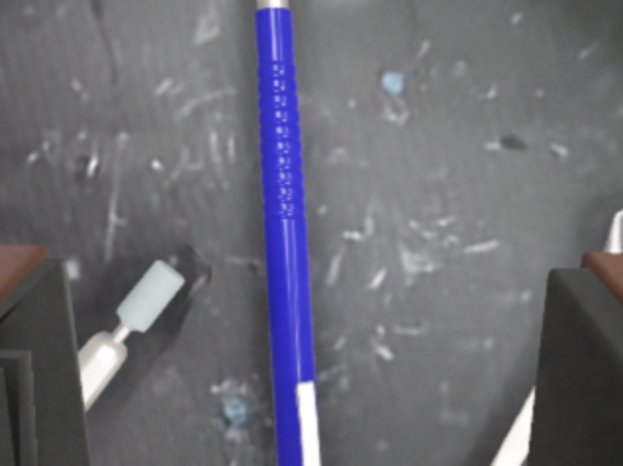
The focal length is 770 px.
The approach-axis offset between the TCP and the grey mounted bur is 6.5 cm.
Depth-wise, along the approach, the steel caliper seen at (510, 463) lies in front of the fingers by 6.1 cm.
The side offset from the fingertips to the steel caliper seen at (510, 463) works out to 3.5 cm to the right.
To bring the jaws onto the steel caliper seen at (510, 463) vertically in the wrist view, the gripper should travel 5.0 cm down.
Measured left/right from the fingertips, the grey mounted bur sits 2.7 cm to the left.
